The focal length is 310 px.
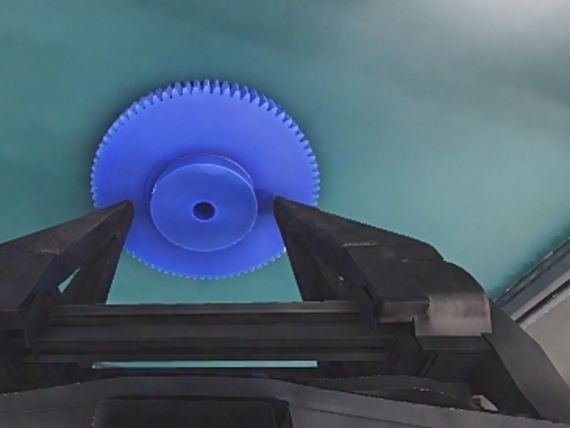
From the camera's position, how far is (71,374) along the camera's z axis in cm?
8.9

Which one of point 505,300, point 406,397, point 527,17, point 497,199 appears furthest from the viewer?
point 505,300

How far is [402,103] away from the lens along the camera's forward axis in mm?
171

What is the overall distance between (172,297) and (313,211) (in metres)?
0.146

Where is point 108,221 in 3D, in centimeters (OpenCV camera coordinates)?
(-7.5, 0.3, 11.4)

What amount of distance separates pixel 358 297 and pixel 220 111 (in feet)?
0.306

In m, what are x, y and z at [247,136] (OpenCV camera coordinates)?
(-0.021, -0.038, 0.145)

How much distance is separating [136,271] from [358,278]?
0.167m

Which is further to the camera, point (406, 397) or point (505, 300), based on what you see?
point (505, 300)

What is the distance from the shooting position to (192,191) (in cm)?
14.6

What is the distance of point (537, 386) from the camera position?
0.085 meters

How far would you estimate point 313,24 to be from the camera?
137 mm

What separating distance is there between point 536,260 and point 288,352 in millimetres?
234

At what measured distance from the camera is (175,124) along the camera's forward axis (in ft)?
0.435

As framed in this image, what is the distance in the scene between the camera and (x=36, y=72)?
0.114 m

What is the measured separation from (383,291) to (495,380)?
28 millimetres

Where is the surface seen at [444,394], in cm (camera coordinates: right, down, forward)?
(3.0, 3.7, 8.2)

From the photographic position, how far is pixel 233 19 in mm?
126

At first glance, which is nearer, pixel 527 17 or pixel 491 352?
pixel 491 352

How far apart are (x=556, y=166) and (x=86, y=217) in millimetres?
246

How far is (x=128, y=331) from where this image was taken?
7.4cm

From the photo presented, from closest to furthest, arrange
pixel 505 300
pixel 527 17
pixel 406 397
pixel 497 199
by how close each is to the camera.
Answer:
pixel 406 397
pixel 527 17
pixel 497 199
pixel 505 300
